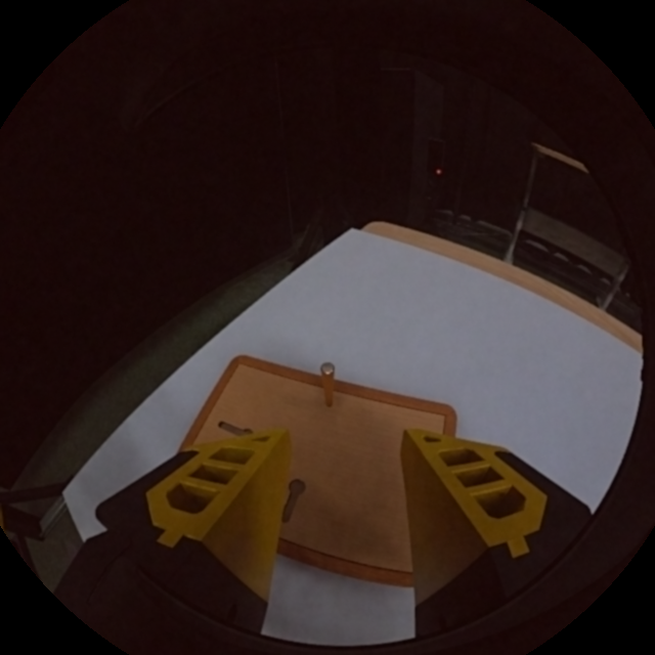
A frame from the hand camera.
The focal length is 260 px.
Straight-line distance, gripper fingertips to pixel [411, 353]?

It measures 147 mm.

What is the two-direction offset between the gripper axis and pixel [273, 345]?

Shift 64 mm left and 29 mm down.

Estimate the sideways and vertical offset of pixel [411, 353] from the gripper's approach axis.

It's 59 mm right and 29 mm down.

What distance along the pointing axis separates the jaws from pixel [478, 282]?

About 222 mm, forward only.

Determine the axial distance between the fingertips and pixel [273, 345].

About 142 mm, forward only.

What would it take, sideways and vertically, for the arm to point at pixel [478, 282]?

Approximately 163 mm right and 21 mm up.

